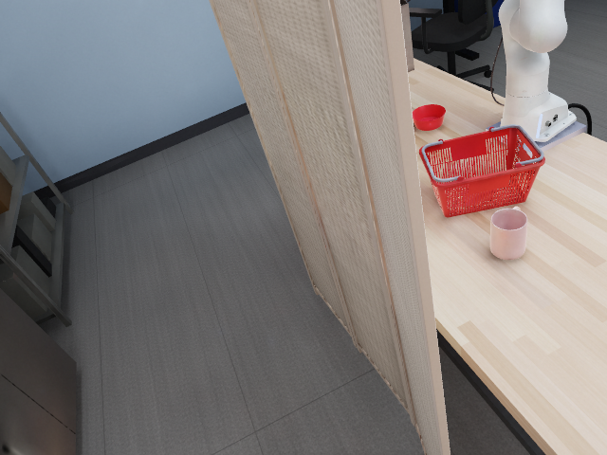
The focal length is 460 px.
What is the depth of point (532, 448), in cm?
131.5
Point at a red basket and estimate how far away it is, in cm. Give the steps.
Pixel: (479, 186)
Edges: (431, 183), (544, 155)
Span in pixels = √((544 - 431)² + (183 - 155)²) = 116 px
True span ≈ 27.7 cm
Distance = focal length × true span / span in pixels = 460 × 27.7 / 116 = 109.8 cm
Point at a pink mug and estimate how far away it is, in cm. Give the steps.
Pixel: (502, 230)
Edges: (508, 208), (508, 259)
Span in pixels = 259 - 208 = 51 px
True span ≈ 12.2 cm
Distance = focal length × true span / span in pixels = 460 × 12.2 / 51 = 110.0 cm
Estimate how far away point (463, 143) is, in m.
1.296
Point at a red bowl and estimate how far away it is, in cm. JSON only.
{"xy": [424, 118], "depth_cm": 168.1}
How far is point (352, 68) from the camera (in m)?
0.700
